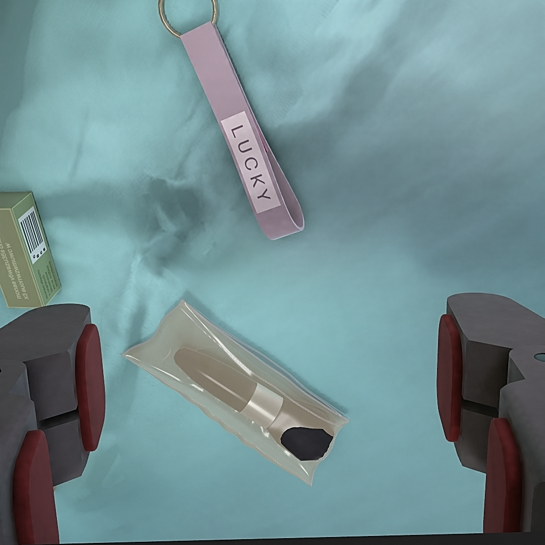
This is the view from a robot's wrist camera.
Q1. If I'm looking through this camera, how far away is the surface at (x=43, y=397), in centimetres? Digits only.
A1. 14.6

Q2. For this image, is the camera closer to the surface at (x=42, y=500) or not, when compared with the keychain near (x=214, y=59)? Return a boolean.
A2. True

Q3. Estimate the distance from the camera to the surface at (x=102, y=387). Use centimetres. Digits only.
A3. 18.2

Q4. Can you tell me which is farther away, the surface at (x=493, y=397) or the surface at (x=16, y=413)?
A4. surface at (x=493, y=397)

